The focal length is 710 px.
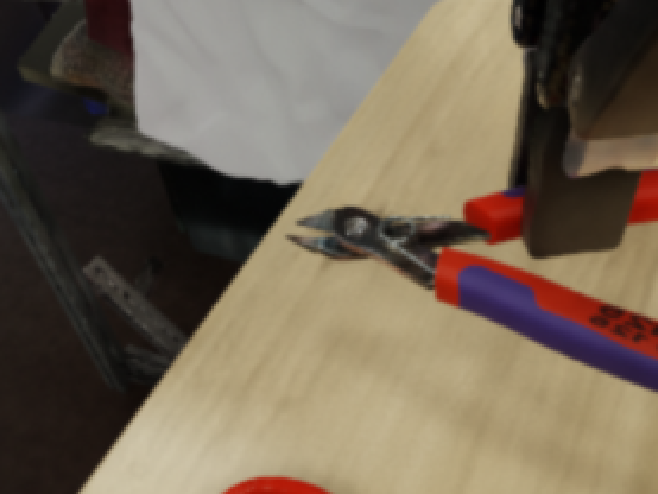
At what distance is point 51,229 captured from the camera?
1.000 m

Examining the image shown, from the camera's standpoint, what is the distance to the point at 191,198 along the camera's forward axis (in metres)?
1.372

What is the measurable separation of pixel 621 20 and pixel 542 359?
0.151 meters

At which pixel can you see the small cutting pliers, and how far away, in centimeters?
[528,302], 14.4 centimeters

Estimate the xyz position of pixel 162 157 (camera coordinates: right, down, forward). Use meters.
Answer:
(-0.208, -0.106, 0.902)

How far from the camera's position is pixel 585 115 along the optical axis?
11.7cm

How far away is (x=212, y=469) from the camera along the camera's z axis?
218 millimetres

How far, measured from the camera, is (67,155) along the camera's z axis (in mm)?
1826

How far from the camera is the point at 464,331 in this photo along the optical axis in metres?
0.248

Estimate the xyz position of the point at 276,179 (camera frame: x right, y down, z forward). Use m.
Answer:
(-0.051, -0.061, 0.693)

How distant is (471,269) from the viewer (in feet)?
0.501

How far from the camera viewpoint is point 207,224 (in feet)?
4.608

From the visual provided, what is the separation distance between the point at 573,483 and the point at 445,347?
6.2 centimetres

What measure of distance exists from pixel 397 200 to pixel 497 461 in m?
0.127

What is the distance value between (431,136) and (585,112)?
0.712ft
